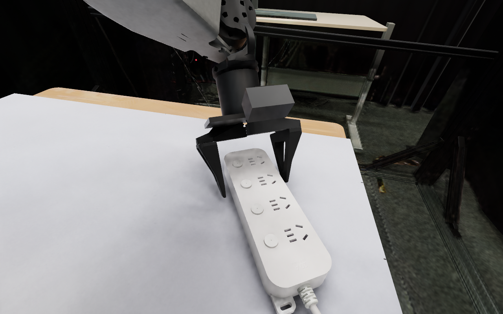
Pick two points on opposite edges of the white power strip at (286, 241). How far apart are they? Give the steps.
Physical size ~ 21.2 cm
Opposite edges: (254, 148), (309, 306)
Apparent size = sqrt((309 - 254)**2 + (306 - 148)**2) = 167 px
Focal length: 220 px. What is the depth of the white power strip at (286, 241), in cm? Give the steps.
Depth = focal length * physical size / apparent size = 220 * 21.2 / 167 = 27.9 cm
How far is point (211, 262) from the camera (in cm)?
23.5
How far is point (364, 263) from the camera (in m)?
0.241
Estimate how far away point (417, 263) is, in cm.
90.1
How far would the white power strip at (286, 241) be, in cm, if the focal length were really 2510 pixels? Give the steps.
Depth = focal length * physical size / apparent size = 2510 * 21.2 / 167 = 318.6 cm
